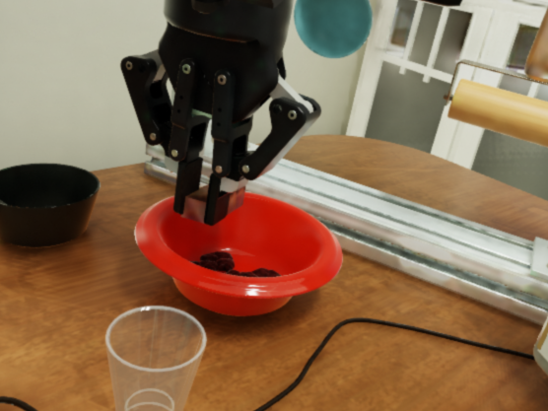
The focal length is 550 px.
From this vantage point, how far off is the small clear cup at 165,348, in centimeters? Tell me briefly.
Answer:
Approximately 28.9 cm.
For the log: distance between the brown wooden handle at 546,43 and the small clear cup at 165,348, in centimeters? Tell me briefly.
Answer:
approx 33.6 cm
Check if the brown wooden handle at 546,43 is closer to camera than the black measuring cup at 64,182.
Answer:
yep
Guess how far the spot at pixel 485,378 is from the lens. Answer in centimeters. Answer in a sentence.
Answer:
It's 37.3 cm away.
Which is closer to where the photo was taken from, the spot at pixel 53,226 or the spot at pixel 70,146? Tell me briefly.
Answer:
The spot at pixel 53,226, I think.
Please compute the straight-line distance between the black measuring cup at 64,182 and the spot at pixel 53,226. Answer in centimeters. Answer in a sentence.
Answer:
My estimate is 7.2 cm.
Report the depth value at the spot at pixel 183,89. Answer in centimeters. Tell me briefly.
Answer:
About 33.5 cm.
